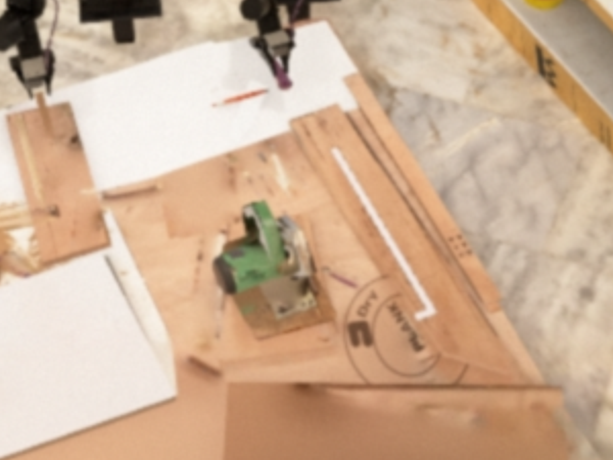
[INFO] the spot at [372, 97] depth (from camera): 12.5 ft
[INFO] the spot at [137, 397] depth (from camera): 10.8 ft
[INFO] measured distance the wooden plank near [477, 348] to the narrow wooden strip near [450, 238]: 1.0 ft
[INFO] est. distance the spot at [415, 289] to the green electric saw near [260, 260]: 1.2 ft
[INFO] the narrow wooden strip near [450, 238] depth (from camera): 11.7 ft
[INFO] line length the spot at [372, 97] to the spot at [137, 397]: 3.3 ft
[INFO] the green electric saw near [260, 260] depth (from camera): 11.0 ft
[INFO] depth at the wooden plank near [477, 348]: 11.0 ft
